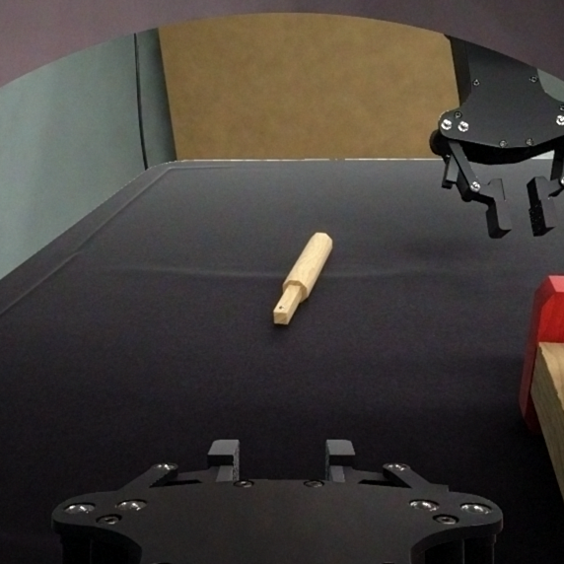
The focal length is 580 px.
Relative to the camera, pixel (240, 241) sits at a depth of 549 mm.
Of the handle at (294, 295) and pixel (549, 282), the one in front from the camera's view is pixel (549, 282).
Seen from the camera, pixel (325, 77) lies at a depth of 1318 mm.
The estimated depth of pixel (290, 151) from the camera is 1418 mm.
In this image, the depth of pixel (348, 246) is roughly 521 mm.
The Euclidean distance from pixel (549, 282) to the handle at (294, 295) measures 187 mm.
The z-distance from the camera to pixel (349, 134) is 1367 mm.
